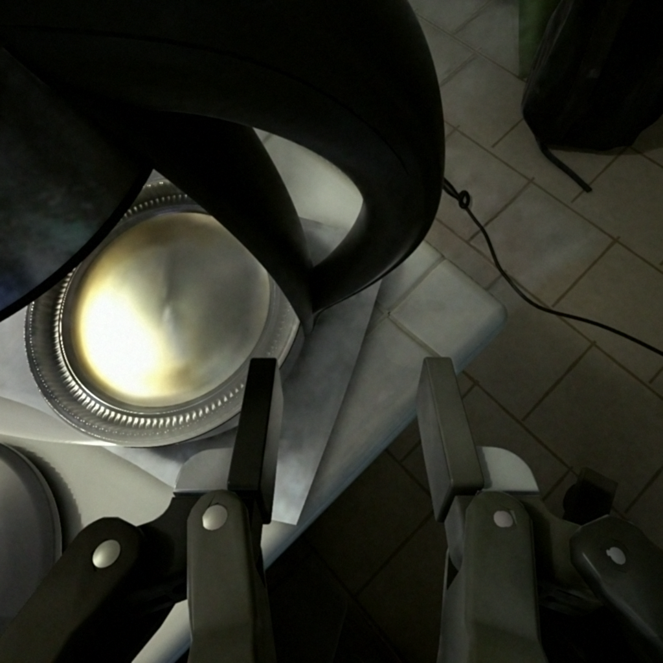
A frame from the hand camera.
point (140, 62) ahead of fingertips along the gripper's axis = 0.3 inches
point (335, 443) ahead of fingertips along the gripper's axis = 1.8 inches
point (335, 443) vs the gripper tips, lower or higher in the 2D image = lower
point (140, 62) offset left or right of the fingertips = 1.5 inches to the left
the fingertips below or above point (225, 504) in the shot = above
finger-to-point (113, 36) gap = 3.5 inches
